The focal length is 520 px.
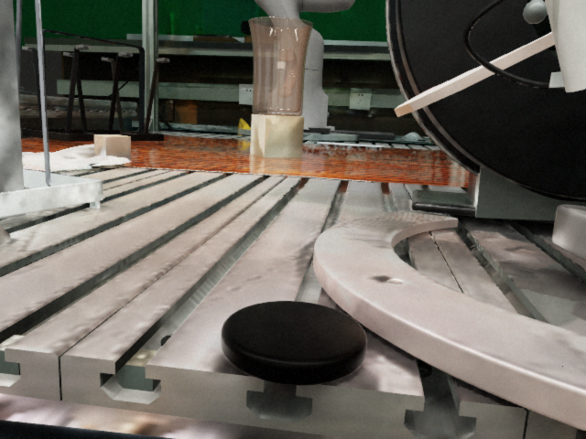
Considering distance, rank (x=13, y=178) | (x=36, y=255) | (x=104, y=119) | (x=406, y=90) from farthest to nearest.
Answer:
(x=104, y=119)
(x=406, y=90)
(x=13, y=178)
(x=36, y=255)

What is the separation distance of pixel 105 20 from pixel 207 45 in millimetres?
651

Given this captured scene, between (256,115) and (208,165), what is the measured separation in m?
0.178

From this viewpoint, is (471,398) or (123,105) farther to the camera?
(123,105)

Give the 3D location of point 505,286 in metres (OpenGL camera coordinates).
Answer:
(0.100, -0.032, -0.243)

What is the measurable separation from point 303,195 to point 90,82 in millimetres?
2205

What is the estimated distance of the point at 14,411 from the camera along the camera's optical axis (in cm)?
13.6

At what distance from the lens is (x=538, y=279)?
22.6cm

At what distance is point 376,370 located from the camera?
13.8 cm

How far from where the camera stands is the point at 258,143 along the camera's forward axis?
0.745m

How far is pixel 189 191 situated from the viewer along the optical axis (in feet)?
1.418

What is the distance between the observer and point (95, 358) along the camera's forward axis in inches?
5.40

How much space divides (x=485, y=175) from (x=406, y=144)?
1285 millimetres

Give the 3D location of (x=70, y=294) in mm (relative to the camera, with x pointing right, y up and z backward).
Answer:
(-81, -27, -187)

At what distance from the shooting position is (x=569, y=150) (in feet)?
0.952

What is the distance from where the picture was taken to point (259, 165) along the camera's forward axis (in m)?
0.621

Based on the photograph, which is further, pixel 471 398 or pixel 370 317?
pixel 370 317
